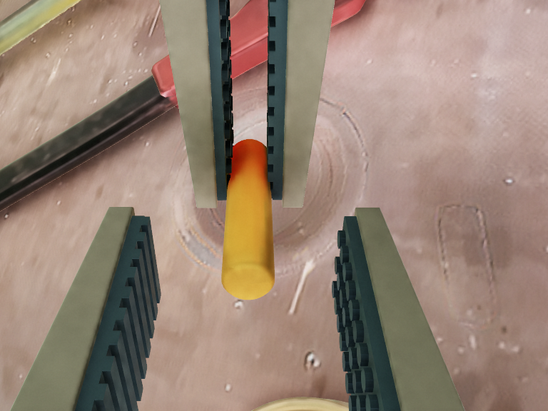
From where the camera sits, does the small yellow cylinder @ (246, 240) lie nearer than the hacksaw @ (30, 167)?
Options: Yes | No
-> Yes
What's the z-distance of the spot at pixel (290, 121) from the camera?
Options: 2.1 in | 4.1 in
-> 4.1 in
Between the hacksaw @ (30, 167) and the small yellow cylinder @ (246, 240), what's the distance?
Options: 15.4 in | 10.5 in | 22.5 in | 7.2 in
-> 10.5 in
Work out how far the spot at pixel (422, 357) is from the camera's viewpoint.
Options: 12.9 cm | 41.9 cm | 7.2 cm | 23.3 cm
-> 7.2 cm
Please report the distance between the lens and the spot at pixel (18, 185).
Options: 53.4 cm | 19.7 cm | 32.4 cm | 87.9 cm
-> 32.4 cm
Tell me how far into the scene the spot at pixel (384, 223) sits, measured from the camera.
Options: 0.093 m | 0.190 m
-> 0.093 m
